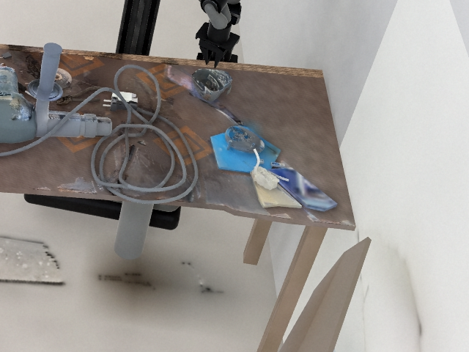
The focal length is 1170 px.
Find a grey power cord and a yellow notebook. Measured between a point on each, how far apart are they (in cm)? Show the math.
Grey power cord: pixel (123, 104), depth ≈ 302.8 cm
Yellow notebook: pixel (274, 196), depth ≈ 293.6 cm
Gap in the image plane ≈ 45.4 cm
Depth gap = 302.8 - 293.6 = 9.2 cm
Total distance = sqrt(gap in the image plane^2 + depth gap^2) = sqrt(45.4^2 + 9.2^2) = 46.3 cm
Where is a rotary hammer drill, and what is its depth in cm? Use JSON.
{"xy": [23, 123], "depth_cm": 284.6}
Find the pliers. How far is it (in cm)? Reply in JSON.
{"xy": [94, 88], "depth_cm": 306.5}
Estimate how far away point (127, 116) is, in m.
3.00
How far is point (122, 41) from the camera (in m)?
3.51
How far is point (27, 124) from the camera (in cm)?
285.1
